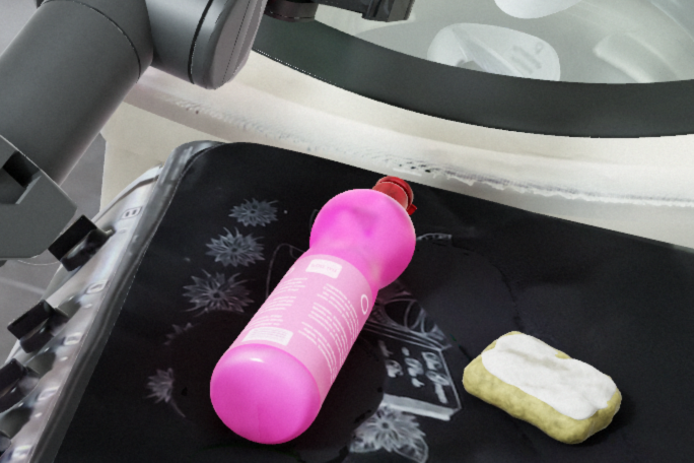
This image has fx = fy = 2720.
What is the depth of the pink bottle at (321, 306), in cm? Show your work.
True size ≈ 6.0 cm
Edges: (281, 280), (359, 332)
Size in pixels = sqrt((359 - 281)^2 + (332 - 280)^2) = 94 px
Depth = focal length * true size / size in pixels = 2720 * 6.0 / 94 = 173.6 cm
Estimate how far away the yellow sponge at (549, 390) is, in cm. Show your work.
True size ≈ 9.5 cm
Edges: (480, 353), (610, 422)
Size in pixels = sqrt((610 - 480)^2 + (422 - 353)^2) = 147 px
Depth = focal length * true size / size in pixels = 2720 * 9.5 / 147 = 175.8 cm
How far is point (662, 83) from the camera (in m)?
2.183
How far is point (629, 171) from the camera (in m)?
2.117
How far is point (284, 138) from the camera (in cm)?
212.5
